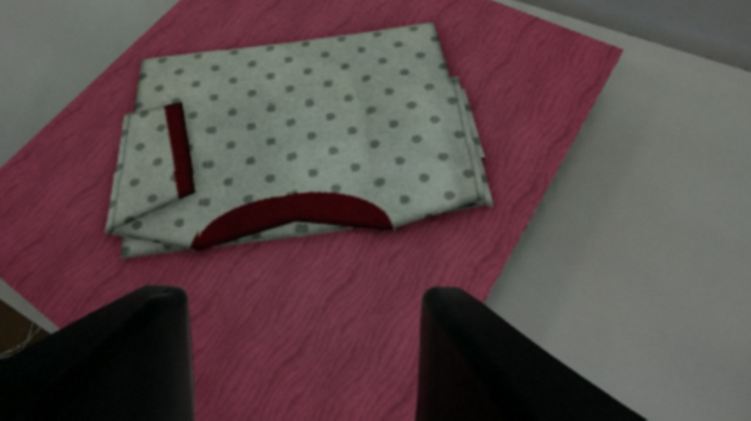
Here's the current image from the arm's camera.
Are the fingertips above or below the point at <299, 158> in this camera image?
Below
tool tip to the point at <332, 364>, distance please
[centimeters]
34.8 cm
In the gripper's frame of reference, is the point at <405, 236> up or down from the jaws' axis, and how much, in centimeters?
Down: 12.2 cm
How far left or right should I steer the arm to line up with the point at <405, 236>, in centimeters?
Right: 5.7 cm
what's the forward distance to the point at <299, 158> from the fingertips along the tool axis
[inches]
15.8 in
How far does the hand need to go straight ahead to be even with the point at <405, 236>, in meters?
0.352 m
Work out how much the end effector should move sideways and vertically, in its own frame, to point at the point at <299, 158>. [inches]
Left: 1.2 in / down: 2.8 in
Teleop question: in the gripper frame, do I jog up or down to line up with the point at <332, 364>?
Down
